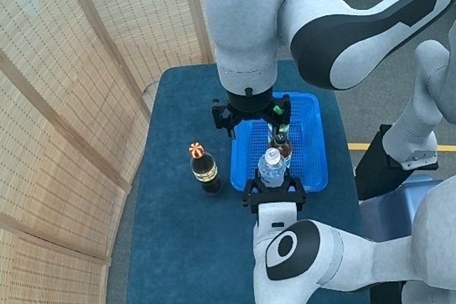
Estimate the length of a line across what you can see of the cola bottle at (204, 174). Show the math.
True size ≈ 5.7 cm
Edges: (197, 178), (217, 169)
Size in pixels = √((217 - 197)² + (178 - 169)²) = 22 px
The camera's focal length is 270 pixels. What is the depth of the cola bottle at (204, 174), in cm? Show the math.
Distance from the camera = focal length × true size / size in pixels = 270 × 5.7 / 22 = 70.0 cm
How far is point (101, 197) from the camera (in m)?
1.429
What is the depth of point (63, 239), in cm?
112.2
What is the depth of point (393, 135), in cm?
76.4
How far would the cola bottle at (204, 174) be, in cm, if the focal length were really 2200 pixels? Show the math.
Distance from the camera = focal length × true size / size in pixels = 2200 × 5.7 / 22 = 570.0 cm
